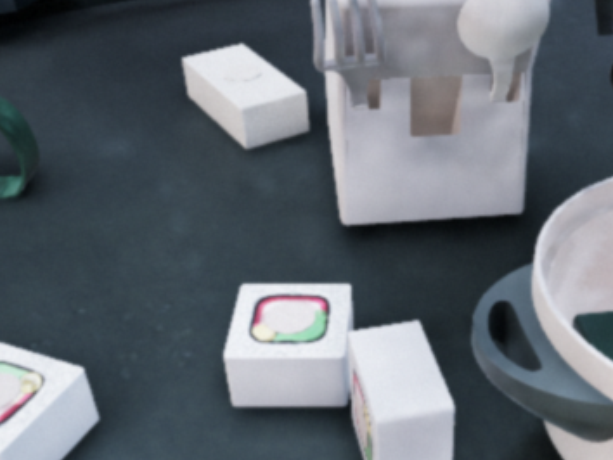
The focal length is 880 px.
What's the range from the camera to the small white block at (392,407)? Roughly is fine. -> 22cm
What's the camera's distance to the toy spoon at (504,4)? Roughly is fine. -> 27cm
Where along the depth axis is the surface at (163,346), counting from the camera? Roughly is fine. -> 31cm
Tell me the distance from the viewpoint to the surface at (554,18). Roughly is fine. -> 54cm
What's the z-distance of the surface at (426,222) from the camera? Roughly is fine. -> 36cm
